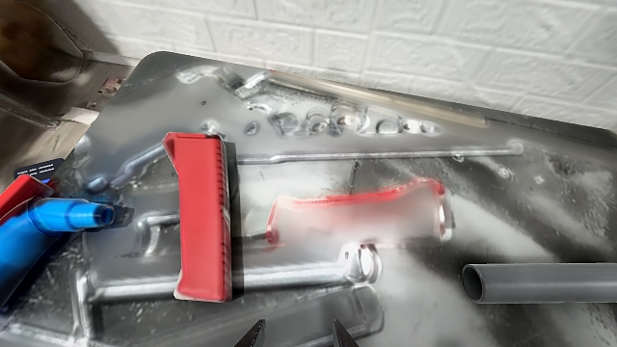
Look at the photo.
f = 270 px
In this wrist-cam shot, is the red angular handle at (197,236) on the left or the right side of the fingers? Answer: left
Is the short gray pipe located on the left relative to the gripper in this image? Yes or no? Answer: No
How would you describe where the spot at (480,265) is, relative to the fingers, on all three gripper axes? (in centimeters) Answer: 10.6 right, 0.5 up, 5.1 forward
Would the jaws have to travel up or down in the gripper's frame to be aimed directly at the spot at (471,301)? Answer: down
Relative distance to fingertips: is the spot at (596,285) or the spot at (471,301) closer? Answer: spot at (471,301)
